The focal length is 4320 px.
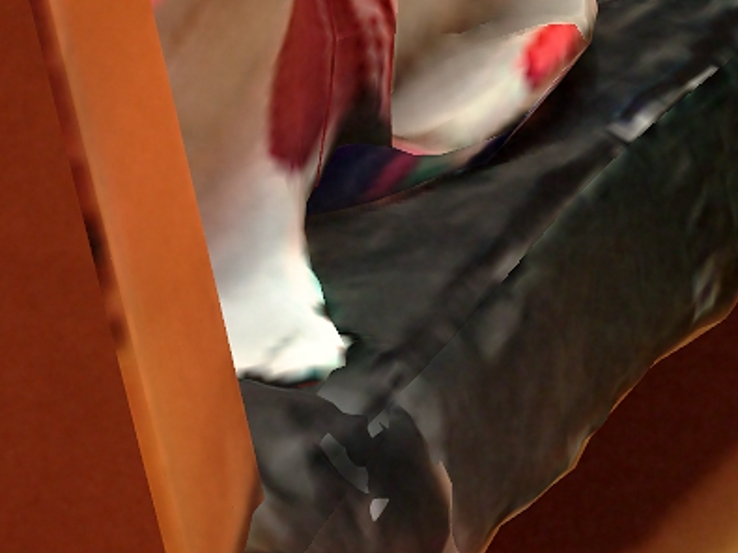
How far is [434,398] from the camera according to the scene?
108.0 cm

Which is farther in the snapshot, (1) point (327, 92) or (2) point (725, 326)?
(2) point (725, 326)

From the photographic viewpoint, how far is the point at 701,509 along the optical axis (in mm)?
1278

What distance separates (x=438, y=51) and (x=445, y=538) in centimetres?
14.9

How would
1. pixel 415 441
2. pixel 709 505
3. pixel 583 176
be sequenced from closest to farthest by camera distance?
pixel 415 441 < pixel 583 176 < pixel 709 505

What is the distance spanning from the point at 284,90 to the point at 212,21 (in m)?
0.050

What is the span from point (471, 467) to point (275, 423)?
67 millimetres

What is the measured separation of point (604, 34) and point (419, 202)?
0.088m

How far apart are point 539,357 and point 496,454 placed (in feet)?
0.095

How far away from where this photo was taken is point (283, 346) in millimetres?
1077

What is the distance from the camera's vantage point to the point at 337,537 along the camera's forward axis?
1049mm

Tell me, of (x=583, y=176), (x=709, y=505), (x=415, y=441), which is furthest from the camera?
(x=709, y=505)

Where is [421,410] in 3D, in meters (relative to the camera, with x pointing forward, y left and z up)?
(1.076, -0.013, -0.033)

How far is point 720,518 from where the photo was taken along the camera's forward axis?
1272 mm

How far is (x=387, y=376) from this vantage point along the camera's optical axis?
1.074 metres

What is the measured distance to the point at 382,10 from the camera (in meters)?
1.113

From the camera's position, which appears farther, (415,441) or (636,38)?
(636,38)

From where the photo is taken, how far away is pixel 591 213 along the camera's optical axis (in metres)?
1.137

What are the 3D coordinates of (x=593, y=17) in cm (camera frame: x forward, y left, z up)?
(117.1, -6.1, 7.0)

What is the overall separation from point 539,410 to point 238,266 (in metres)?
0.088

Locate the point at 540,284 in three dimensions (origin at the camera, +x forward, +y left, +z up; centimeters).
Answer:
(111.9, -4.4, -0.2)

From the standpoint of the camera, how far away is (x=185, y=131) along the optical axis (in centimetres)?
108.5
